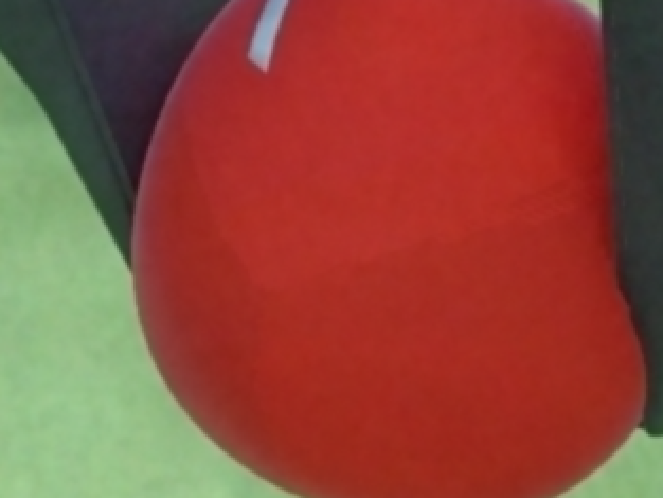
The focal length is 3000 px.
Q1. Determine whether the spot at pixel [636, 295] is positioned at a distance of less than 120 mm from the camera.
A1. No

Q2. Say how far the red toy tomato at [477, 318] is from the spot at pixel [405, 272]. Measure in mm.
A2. 7 mm

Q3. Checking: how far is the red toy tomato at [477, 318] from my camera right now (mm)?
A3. 244 mm

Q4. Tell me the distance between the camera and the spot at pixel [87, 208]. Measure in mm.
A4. 356 mm

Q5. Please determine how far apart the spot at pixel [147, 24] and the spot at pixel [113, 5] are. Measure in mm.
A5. 6 mm

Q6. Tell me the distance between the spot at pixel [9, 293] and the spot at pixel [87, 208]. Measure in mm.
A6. 15 mm

